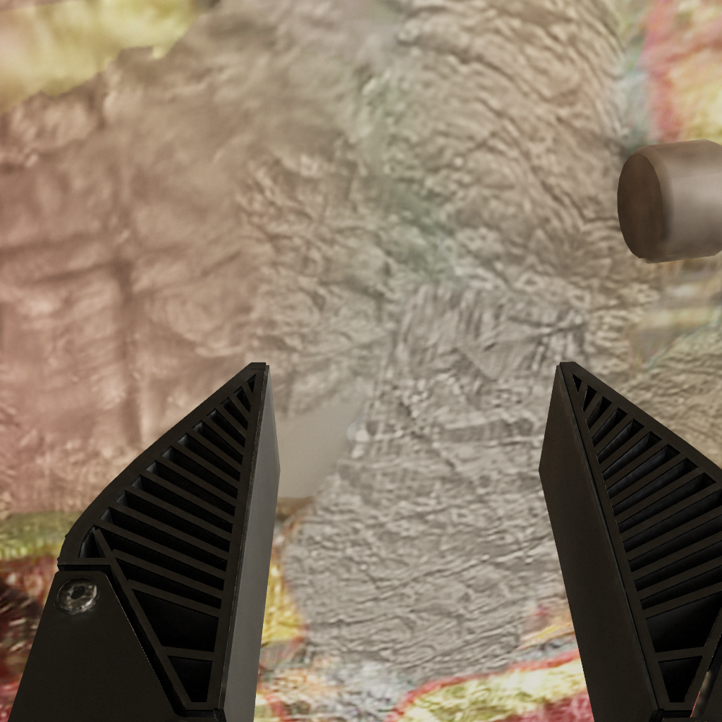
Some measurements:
**Question:** Which is further into the scene, the spot at pixel [132, 114] or the spot at pixel [433, 658]?
**Answer:** The spot at pixel [433, 658].

**Question:** Camera distance of the spot at pixel [173, 180]? Roughly is fine.
**Answer:** 20 cm.

**Question:** Estimate, in the real 3D scene, the distance from the spot at pixel [482, 300] to the spot at pixel [377, 644]. Roughly is fine.
**Answer:** 11 cm.

**Question:** From where the camera sits, does the spot at pixel [482, 300] lie nearer than the spot at pixel [377, 644]? Write 1 for yes and 0 for no.
**Answer:** 1

**Question:** Is the spot at pixel [125, 359] less than 47 cm from the camera? Write 1 for yes and 0 for no.
**Answer:** 1

**Question:** In this picture, how far from the camera is the spot at pixel [237, 314]? Roughly is fine.
**Answer:** 21 cm.

